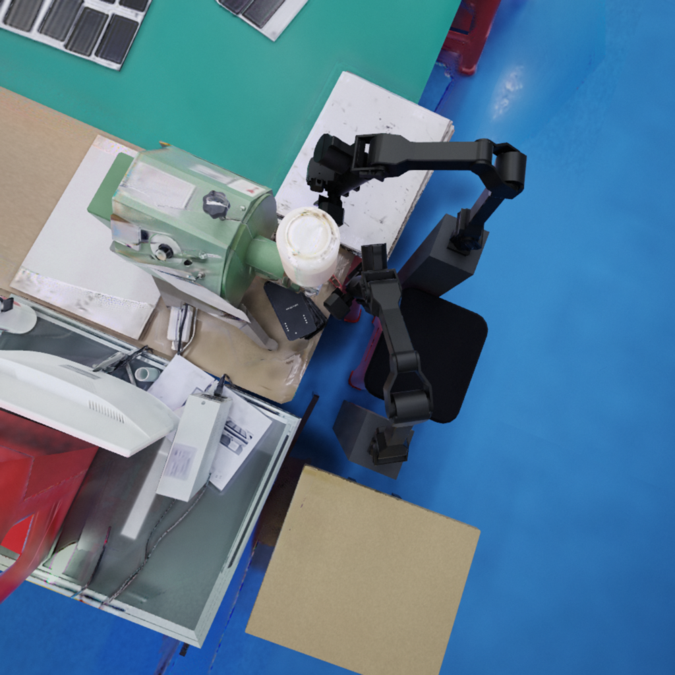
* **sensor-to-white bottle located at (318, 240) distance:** 62 cm.
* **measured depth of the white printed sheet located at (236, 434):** 104 cm.
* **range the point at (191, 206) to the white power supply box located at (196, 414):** 44 cm.
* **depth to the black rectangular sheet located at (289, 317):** 97 cm.
